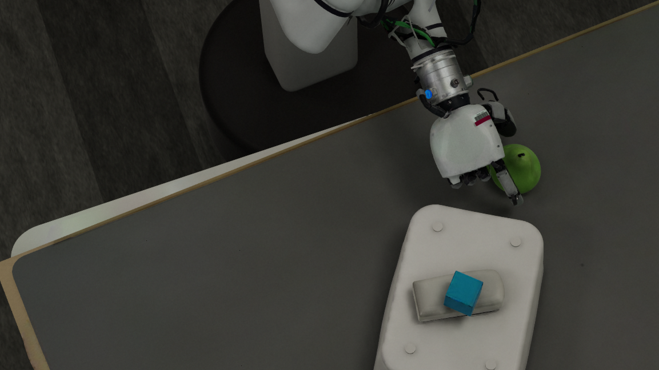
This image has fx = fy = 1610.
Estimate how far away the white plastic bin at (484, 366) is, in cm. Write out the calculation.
Physical size: about 20.0 cm
Opposite edges: (388, 297), (533, 326)
Size in pixels = sqrt((533 - 388)^2 + (326 - 297)^2) = 148 px
Depth = focal length * physical size / size in pixels = 1610 * 20.0 / 148 = 217.6 cm
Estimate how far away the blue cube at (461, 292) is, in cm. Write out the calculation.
Physical size: about 4.3 cm
Opposite edges: (448, 287), (477, 299)
Size in pixels = sqrt((477 - 448)^2 + (299 - 287)^2) = 31 px
Depth = focal length * physical size / size in pixels = 1610 * 4.3 / 31 = 223.3 cm
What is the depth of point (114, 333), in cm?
225.8
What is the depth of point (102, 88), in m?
3.34
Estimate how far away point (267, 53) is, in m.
3.07
